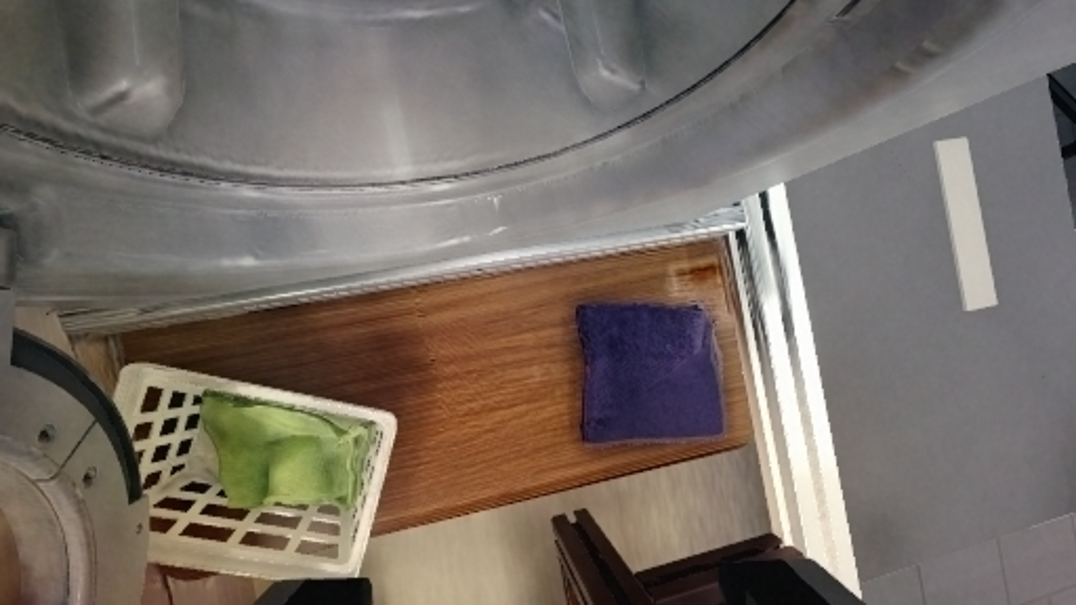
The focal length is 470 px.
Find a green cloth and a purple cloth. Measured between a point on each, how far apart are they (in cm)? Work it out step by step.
Green cloth: pixel (244, 444), depth ≈ 30.7 cm
Purple cloth: pixel (663, 351), depth ≈ 36.5 cm
Difference across the image ≈ 29.4 cm
Depth difference = 36.5 - 30.7 = 5.8 cm
Straight-line distance = √(difference across the image² + depth difference²) = √(29.4² + 5.8²) = 30.0 cm
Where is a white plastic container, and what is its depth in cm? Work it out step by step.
Pixel: (133, 385)
Edges: (222, 573), (259, 386)
Size in the image = √((259 - 222)² + (573 - 386)²) = 191 px
Real size ≈ 10.1 cm
Distance = focal length × real size / size in the image = 470 × 10.1 / 191 = 24.9 cm
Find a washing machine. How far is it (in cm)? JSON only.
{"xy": [721, 154], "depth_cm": 19.9}
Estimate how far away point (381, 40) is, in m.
0.241
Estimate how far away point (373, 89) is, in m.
0.240
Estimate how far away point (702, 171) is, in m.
0.209
